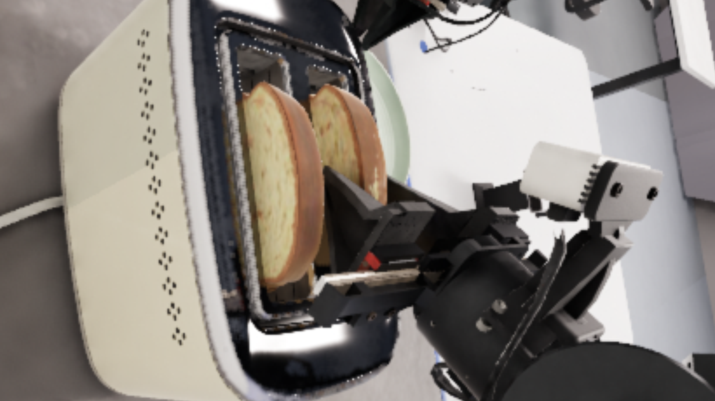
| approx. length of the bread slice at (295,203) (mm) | 93 |
